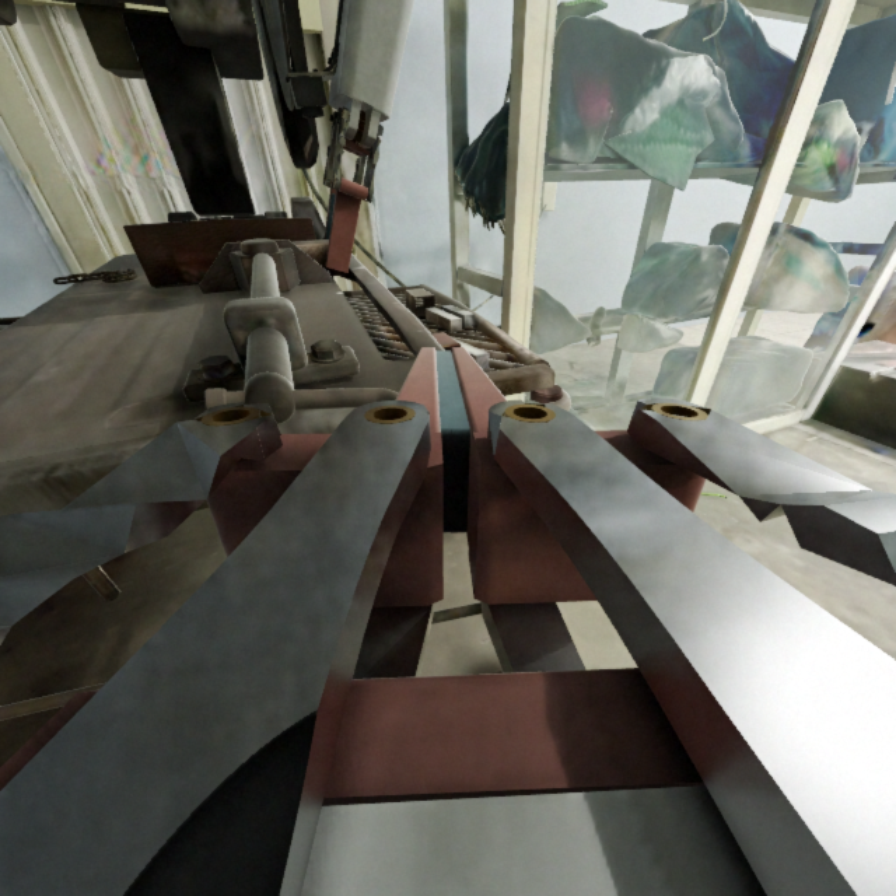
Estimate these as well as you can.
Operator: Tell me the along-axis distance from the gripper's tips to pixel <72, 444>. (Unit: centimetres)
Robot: 3.4
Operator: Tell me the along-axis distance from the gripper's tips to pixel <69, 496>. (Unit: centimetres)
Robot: 2.6
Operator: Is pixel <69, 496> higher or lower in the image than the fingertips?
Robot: lower
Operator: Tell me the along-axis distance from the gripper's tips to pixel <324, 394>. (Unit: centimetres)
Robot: 2.2
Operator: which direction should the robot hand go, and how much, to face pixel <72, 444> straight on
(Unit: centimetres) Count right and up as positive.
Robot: (-15.2, -3.4)
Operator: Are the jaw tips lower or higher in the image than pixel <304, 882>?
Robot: higher
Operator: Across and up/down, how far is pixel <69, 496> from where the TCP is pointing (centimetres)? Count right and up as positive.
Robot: (-15.6, -5.4)
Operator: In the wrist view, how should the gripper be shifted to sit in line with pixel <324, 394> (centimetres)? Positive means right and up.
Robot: (-4.3, -1.0)
